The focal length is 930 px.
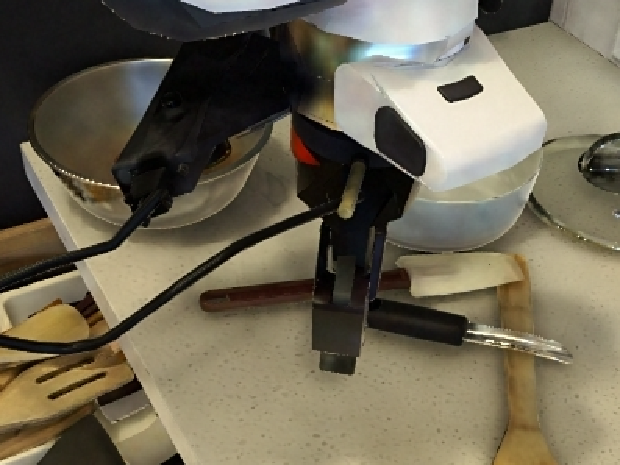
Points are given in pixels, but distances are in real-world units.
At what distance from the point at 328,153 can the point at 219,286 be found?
32.0cm

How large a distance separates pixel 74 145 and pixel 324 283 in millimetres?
435

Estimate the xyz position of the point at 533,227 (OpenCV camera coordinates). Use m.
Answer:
(0.197, -0.005, 0.808)

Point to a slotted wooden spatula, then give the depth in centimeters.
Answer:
(25,409), 74.9 centimeters

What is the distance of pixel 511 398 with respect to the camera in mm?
636

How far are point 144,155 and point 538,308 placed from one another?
0.420 m

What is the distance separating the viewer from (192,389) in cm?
65.3

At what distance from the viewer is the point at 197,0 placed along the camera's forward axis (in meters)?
0.334

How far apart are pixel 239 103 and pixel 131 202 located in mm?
76

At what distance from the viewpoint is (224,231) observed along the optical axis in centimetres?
79.0

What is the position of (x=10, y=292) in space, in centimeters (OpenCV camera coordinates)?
(-27.8, 5.7, 88.5)

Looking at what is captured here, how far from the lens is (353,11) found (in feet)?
1.259

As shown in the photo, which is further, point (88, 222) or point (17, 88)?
point (17, 88)

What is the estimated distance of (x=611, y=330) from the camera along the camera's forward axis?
71.0 centimetres

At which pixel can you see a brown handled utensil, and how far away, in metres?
(473, 269), 0.745 metres

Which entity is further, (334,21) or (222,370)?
(222,370)

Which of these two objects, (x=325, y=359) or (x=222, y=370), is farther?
(x=222, y=370)

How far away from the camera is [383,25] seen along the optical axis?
15.14 inches

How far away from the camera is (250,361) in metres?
0.675
